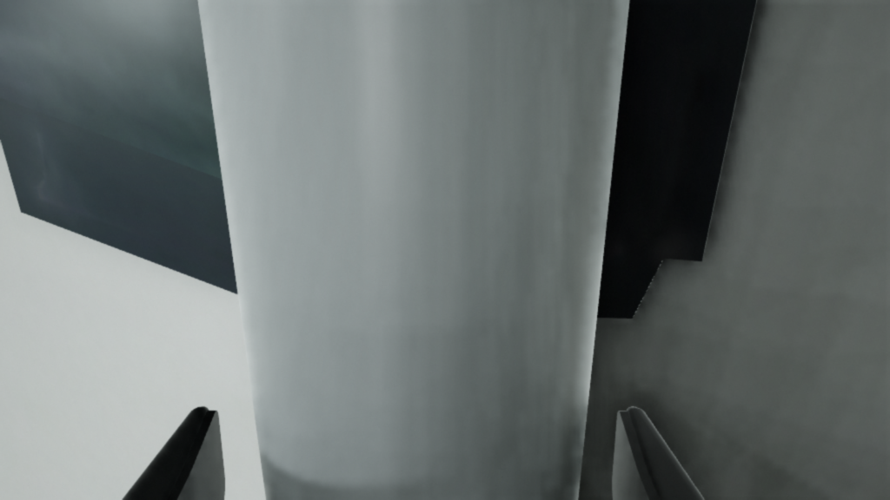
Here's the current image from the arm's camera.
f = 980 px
Q: How far apart sideways are the gripper tips and the surface at [47, 249], and in what direction?
A: It's 7.1 centimetres to the left.
Q: how far forward along the gripper's axis is the surface at [53, 372] relative to the finger tips
A: About 7.6 centimetres, forward only.
Q: How far does the hand have to reach forward to get level with the surface at [601, 433]?
A: The surface at [601, 433]: 1.1 centimetres.
Q: Does the direction the gripper faces take it within 1 centimetre of the surface at [601, 433]?
A: no
Q: Sideways move to line up with the surface at [53, 372], please.
A: Probably 7.7 centimetres to the left.
